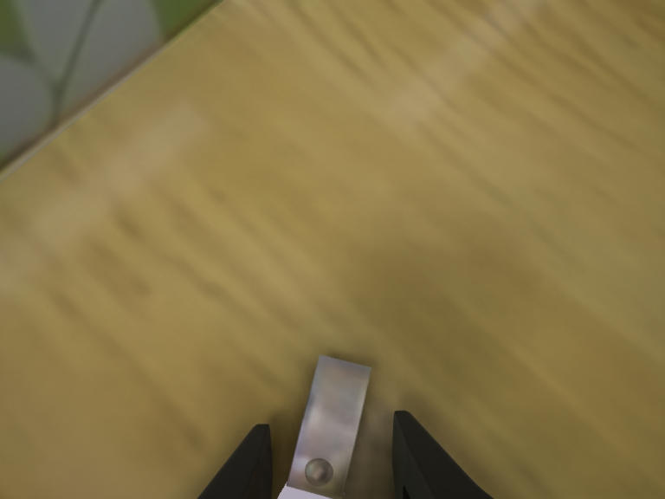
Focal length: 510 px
Can you tell how far point (211, 395) is from the camera? Roughly is fine. Spell it out.
=> five inches
how far is point (412, 225) from point (333, 263) in real life
Roughly is fine. Spell it out.
=> one inch
Could you work out the distance between point (423, 414) and point (55, 281)? Roughly is fine. Spell it out.
=> four inches
depth of point (423, 414)
Roughly is fine. Spell it out.
=> five inches
please estimate depth for point (223, 140)
Roughly is fine. Spell it out.
=> six inches
